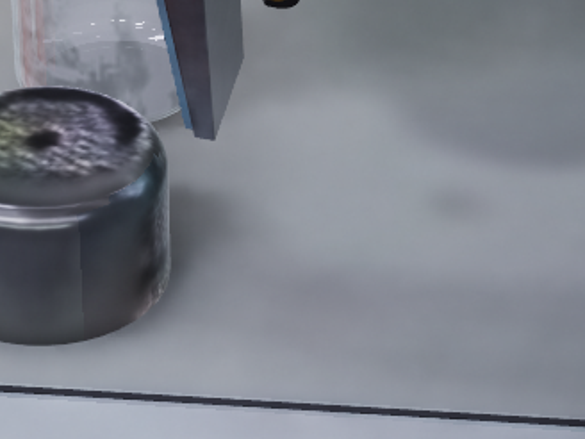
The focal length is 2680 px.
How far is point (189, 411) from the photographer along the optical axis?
65.7 cm

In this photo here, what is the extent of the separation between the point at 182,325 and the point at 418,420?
0.069m

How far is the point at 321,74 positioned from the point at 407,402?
0.155 meters

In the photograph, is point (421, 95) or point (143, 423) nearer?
point (143, 423)

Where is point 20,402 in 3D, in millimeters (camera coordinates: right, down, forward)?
(-67, 45, 660)

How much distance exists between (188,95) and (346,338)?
0.407 ft

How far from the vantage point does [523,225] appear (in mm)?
721

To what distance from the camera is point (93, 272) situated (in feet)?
2.186

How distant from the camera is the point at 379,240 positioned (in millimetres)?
715

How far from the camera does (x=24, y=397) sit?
25.98 inches

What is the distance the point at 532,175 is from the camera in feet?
2.432

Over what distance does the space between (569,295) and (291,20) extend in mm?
157

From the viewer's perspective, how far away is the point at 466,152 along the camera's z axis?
0.751 meters

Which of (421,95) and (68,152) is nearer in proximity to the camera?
(68,152)

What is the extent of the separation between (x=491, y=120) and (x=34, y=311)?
6.40 inches

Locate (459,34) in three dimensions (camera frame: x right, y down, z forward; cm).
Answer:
(5.0, -5.5, 80.4)

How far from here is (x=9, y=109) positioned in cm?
69.0

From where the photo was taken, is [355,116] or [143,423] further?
[355,116]

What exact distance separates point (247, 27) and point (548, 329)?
0.169 meters

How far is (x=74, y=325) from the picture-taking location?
673 millimetres

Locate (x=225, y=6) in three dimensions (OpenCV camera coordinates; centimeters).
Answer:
(-1.4, -4.5, 56.6)
